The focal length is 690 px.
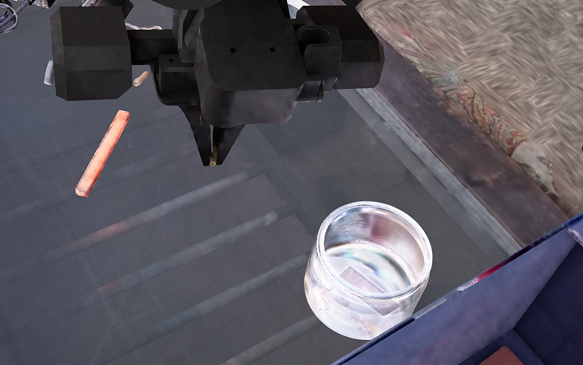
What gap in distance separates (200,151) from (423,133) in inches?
8.10

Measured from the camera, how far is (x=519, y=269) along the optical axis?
0.34 m

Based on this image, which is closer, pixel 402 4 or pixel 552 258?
pixel 552 258

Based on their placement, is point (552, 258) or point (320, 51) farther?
point (552, 258)

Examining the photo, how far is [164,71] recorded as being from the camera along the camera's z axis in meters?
0.37

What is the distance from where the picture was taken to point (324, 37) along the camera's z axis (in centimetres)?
34.4

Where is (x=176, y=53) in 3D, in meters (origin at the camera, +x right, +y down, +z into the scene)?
(-0.065, -0.073, 0.391)

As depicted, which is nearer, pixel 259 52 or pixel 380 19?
pixel 259 52

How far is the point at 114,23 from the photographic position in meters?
0.38

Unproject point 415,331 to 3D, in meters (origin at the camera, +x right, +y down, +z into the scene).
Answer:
(0.055, 0.066, 0.305)

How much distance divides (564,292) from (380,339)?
16.4 centimetres

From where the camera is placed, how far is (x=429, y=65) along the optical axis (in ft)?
2.45

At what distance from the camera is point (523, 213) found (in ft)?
1.70

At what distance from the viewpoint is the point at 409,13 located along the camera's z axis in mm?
799

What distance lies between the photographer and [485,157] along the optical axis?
0.55m

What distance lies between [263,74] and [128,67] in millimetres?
78

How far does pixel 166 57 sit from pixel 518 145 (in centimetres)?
42.5
